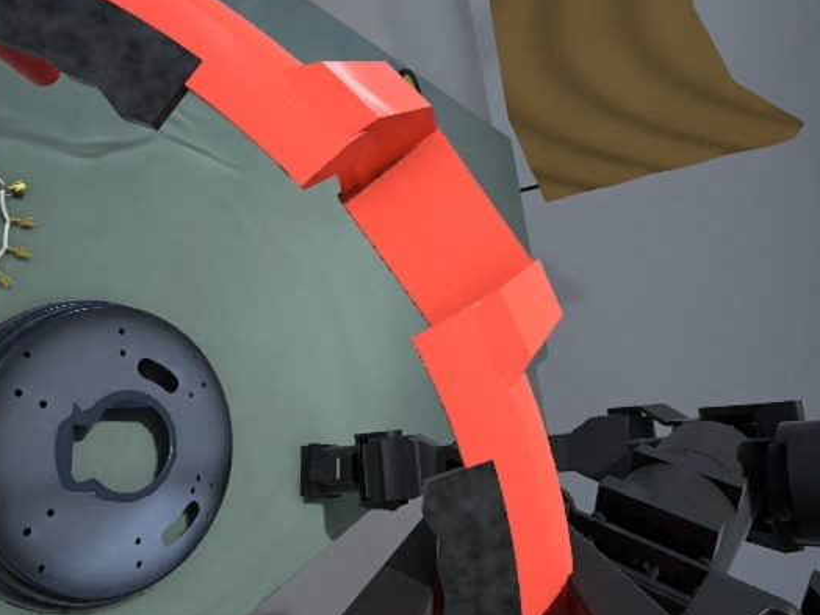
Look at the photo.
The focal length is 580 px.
Before grasping the dark metallic disc at (93, 517), should you move the gripper right? Return a boolean.
Answer: False
In gripper-forward terms, how far away is the dark metallic disc at (93, 517) from the tips (cm)?
Answer: 26.7cm.
